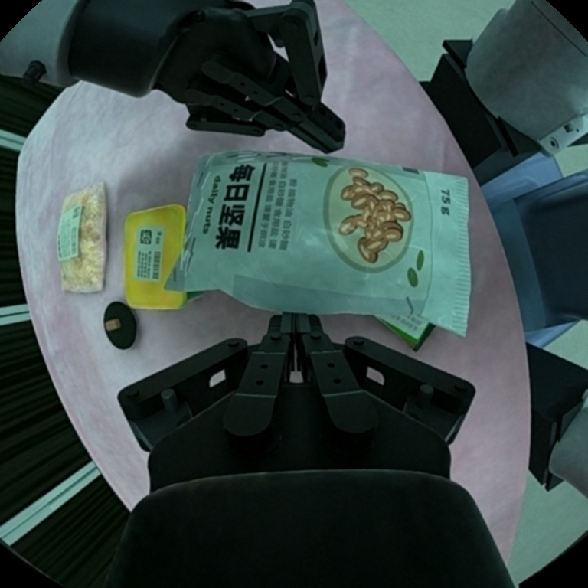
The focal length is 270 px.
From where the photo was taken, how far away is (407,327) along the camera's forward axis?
0.224 metres

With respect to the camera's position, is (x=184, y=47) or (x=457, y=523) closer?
(x=457, y=523)

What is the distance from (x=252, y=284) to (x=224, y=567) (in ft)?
0.448

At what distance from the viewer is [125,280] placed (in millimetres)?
220

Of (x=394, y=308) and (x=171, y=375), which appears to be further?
(x=394, y=308)

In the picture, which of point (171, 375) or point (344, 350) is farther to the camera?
point (344, 350)

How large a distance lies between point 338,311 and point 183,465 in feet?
0.364

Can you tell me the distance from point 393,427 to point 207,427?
2.05 inches

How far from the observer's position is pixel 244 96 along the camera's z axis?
0.123 m

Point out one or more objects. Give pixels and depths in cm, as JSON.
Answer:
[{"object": "snack bag", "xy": [334, 264], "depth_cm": 12.7}]

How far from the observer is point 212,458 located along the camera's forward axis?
0.055 meters

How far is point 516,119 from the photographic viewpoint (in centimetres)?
17.0

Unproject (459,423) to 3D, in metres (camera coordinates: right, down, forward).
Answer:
(0.058, 0.045, 0.074)

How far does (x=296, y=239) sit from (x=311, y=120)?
0.272 ft

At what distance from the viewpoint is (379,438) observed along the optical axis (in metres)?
0.061

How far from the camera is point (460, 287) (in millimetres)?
149

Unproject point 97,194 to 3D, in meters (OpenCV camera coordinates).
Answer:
(-0.261, -0.132, 0.270)

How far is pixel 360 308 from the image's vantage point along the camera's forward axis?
0.468 ft
